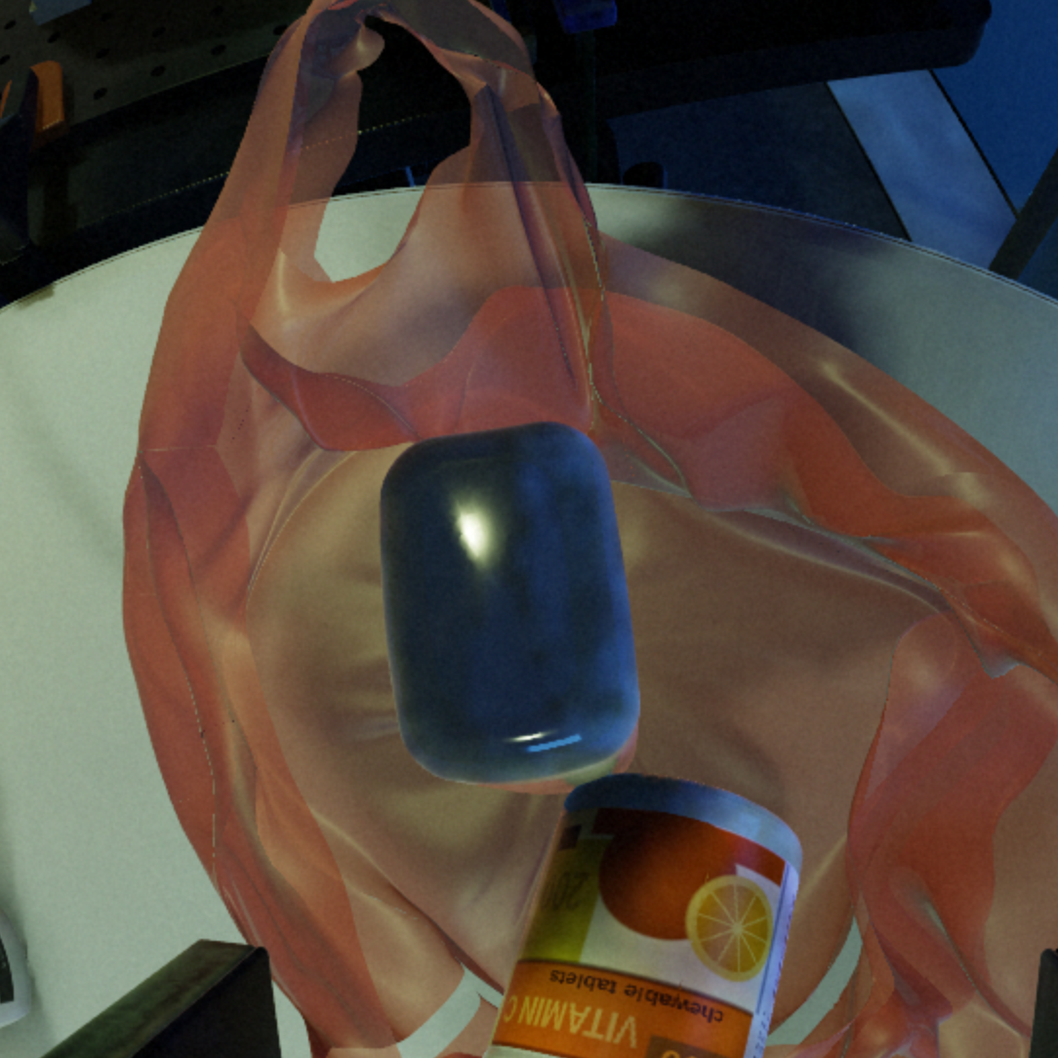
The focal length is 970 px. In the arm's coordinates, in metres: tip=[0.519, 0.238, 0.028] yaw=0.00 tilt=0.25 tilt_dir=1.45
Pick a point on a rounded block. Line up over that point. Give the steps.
Rounded block: pixel (469, 649)
Going straight down, the gripper lands at: (642, 925)
Offset right in the picture ≈ -0.027 m
Offset up in the picture ≈ 0.047 m
Picture right, in the arm's axes = (cos(yaw), sin(yaw)) = (cos(0.00), sin(0.00)) = (1.000, 0.000)
Picture up, in the arm's axes = (-sin(yaw), cos(yaw)) = (0.000, 1.000)
Move = offset right × picture right + offset up × picture up = -0.027 × (1.000, 0.000) + 0.047 × (0.000, 1.000) = (-0.027, 0.047) m
New position = tip + move = (0.519, 0.238) + (-0.027, 0.047) = (0.492, 0.285) m
Length of the move = √((-0.027)² + 0.047²) = 0.054 m
Lined up to begin with (within 0.02 m)? 0.054 ≥ 0.02, so no
